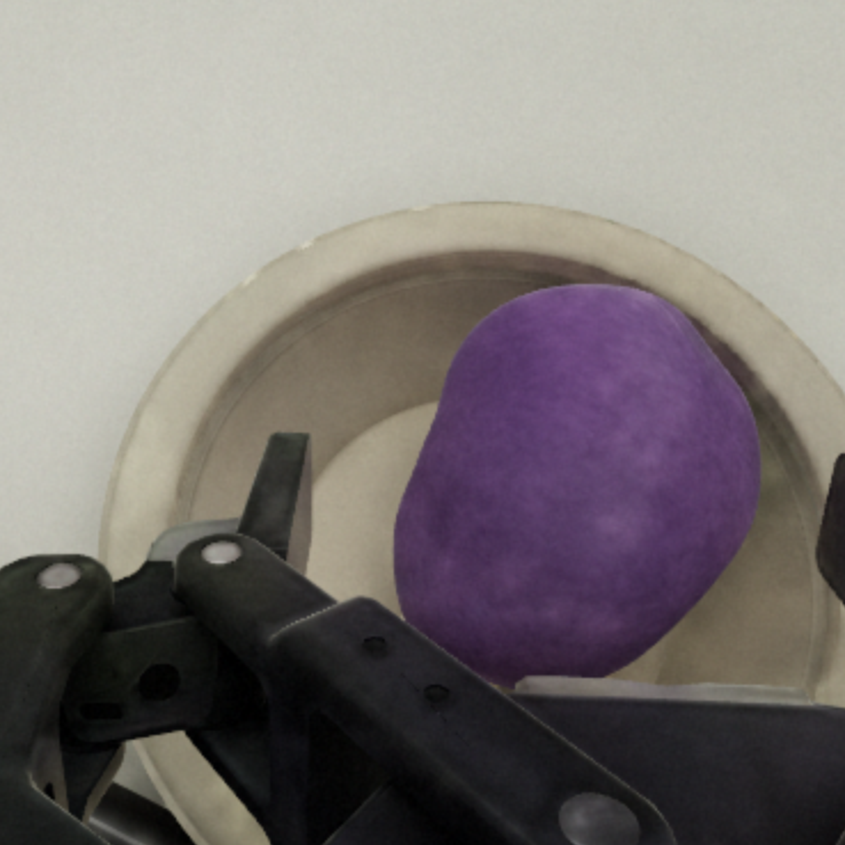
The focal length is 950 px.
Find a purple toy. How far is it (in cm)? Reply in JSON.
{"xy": [566, 399], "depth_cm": 16.2}
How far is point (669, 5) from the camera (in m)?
0.294
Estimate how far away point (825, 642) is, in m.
0.187
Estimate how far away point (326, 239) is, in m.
0.216
